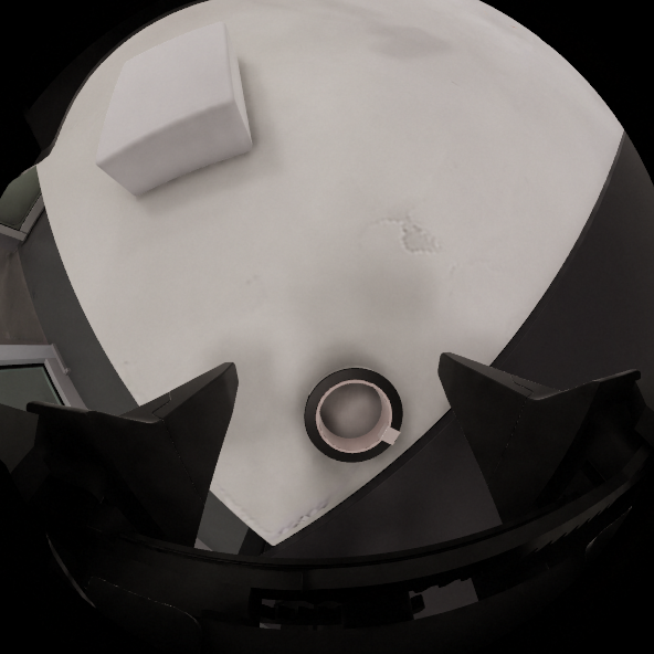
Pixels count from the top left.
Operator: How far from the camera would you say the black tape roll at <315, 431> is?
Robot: 142 mm
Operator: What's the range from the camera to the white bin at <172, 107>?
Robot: 118 mm
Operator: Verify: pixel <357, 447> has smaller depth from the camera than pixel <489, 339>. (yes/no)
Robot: yes
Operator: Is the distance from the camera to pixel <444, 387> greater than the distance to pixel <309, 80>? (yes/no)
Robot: no
